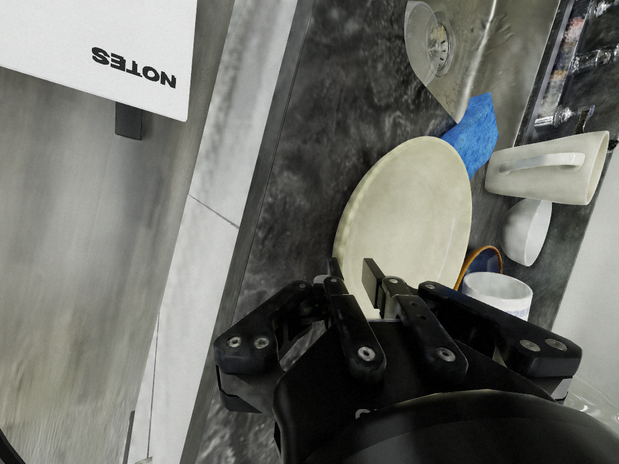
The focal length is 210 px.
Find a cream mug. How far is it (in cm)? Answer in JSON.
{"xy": [573, 162], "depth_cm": 24.7}
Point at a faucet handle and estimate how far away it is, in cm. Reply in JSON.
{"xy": [585, 116], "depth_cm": 39.0}
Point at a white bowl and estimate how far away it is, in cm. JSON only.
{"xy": [529, 227], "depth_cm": 37.4}
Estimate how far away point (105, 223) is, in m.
0.76
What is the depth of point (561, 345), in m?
0.08
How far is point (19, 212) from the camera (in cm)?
64.7
